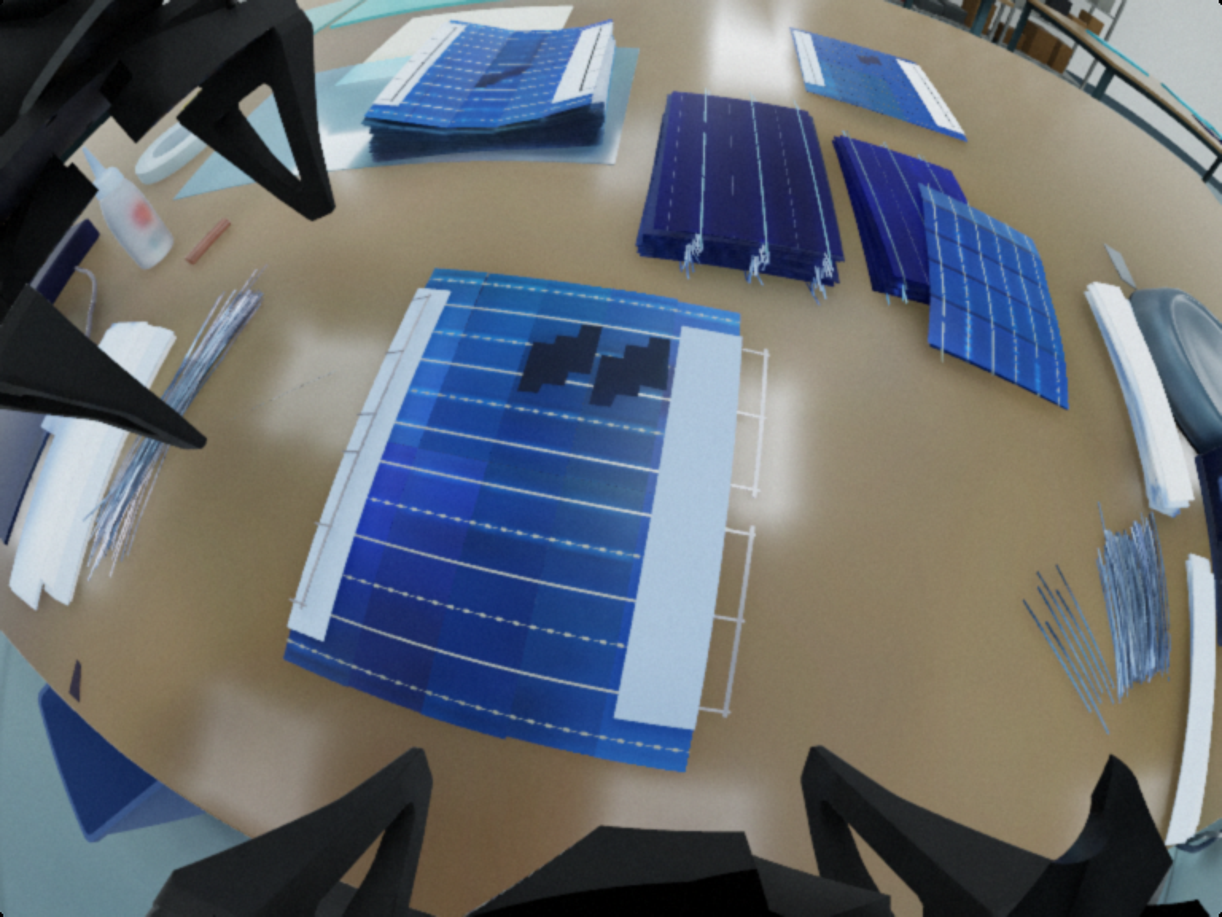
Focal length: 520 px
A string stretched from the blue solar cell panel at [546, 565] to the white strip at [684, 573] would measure 5 centimetres.
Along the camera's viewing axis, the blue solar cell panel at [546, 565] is 20 centimetres out.
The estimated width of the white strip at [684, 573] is 3 centimetres.
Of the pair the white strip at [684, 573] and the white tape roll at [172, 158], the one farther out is the white tape roll.
